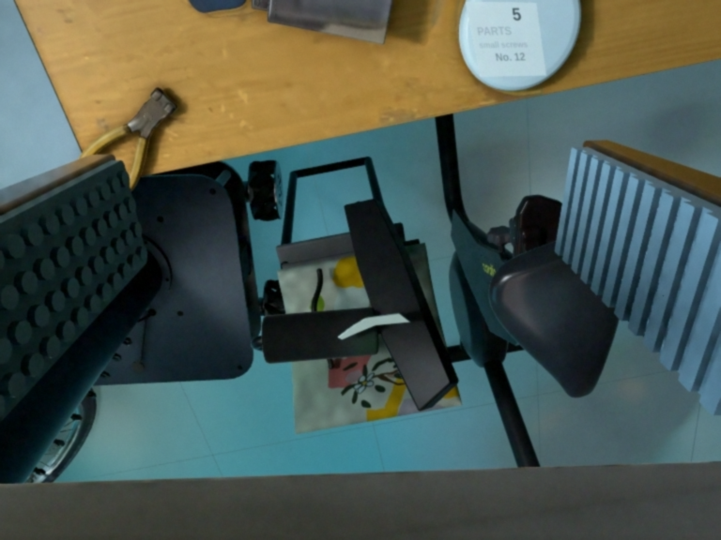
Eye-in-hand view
Going by depth from the camera, is the spot at column 79, row 254 the nearer one relative to the pliers at pixel column 141, row 123?
a: No
b: Yes
b: Yes
Which of the spot at column 168, row 181 and the spot at column 79, row 394 is at the greater distance from the camera?
a: the spot at column 168, row 181
b: the spot at column 79, row 394
a: the spot at column 168, row 181
Is the spot at column 19, row 178 or the spot at column 500, row 410 the nearer one?
a: the spot at column 500, row 410
b: the spot at column 19, row 178
b: the spot at column 19, row 178
How far from the spot at column 244, row 326 is the pliers at pixel column 141, row 123?
a: 29.4in
b: 19.9in
a: 29.4in
Determine the distance from the spot at column 500, row 410 to the spot at column 79, row 254.
a: 25.0in
b: 41.8in
b: 41.8in
Give me the range from the camera to the spot at column 244, row 326.
a: 19.4in
b: 42.2in
b: 42.2in
25in — is the spot at column 446, row 203 closer than that to the camera?
a: Yes
b: No
b: No
Estimate how far the spot at column 168, row 181 lies from the spot at column 446, row 203 in the physical scene.
a: 25.6in
b: 13.3in
a: 25.6in
